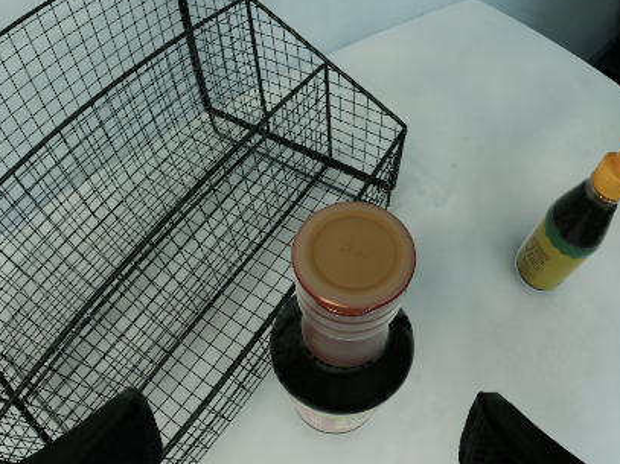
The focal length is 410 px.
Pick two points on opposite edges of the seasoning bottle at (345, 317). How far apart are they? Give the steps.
Physical size ≈ 5.6 cm
Opposite edges: (276, 316), (408, 318)
Size in the image = √((408 − 276)² + (318 − 316)²) = 132 px
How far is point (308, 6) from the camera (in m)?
0.49
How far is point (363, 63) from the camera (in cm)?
55.9
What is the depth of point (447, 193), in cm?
41.7
